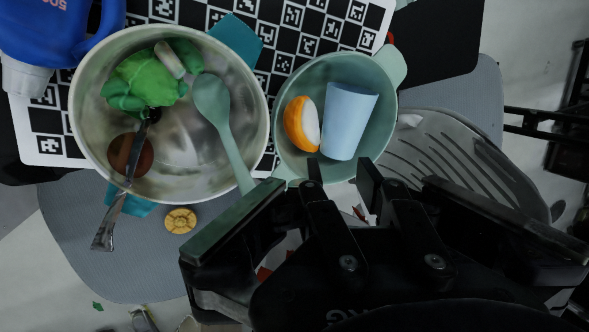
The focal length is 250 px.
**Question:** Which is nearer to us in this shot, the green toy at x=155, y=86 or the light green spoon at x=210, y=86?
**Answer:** the green toy

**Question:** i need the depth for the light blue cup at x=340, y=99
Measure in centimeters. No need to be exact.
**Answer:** approx. 22cm

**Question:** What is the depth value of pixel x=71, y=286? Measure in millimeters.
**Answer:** approx. 1088mm

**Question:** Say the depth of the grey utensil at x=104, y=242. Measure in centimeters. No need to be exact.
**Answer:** approx. 16cm

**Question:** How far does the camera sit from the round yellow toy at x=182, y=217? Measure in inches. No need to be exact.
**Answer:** approx. 24in

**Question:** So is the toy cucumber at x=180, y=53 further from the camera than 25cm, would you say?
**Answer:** nope

